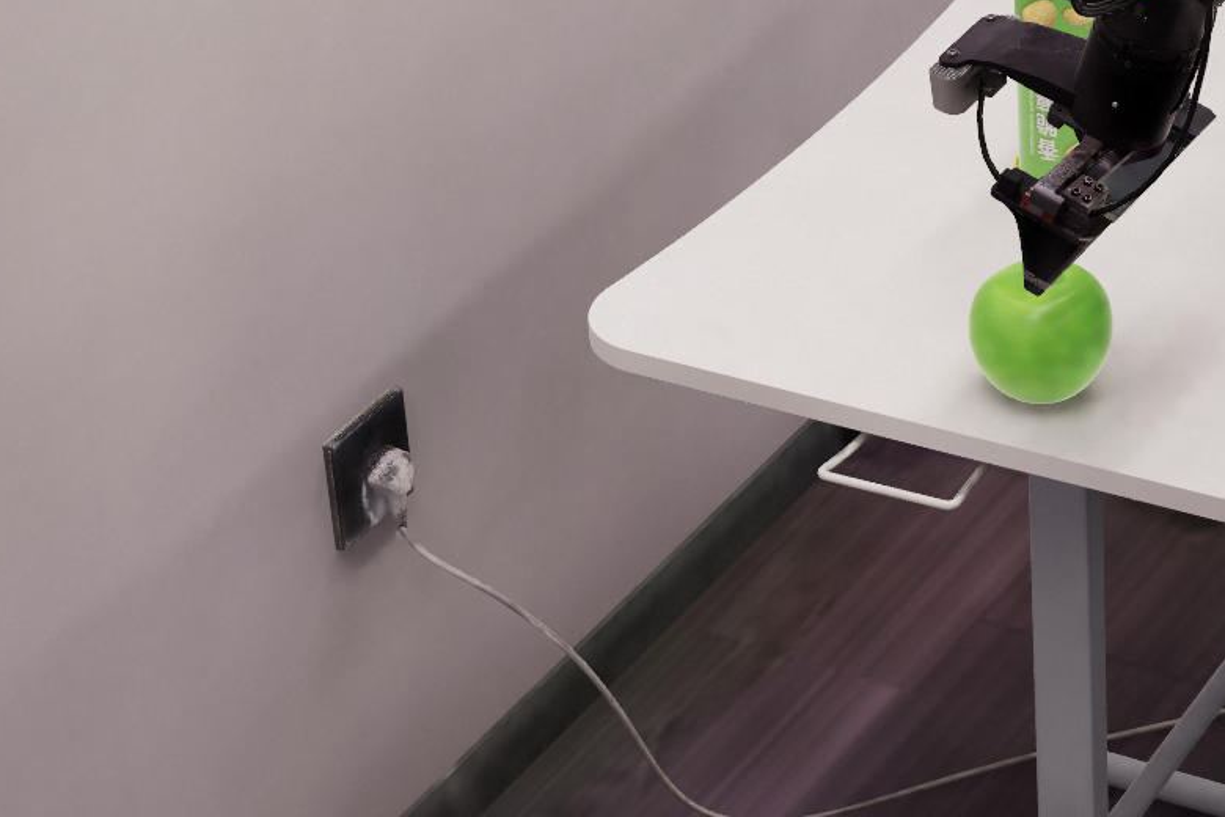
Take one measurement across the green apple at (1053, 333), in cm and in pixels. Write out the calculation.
Physical size ≈ 8.0 cm
Edges: (967, 328), (1111, 337)
Size in pixels = √((1111 - 967)² + (337 - 328)²) = 144 px
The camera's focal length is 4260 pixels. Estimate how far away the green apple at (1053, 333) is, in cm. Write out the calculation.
Depth = focal length × physical size / size in pixels = 4260 × 8.0 / 144 = 236.7 cm
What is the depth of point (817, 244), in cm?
255.6
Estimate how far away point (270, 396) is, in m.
2.83
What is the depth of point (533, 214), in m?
3.06
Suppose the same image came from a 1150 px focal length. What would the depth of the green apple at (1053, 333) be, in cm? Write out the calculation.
Depth = focal length × physical size / size in pixels = 1150 × 8.0 / 144 = 63.9 cm
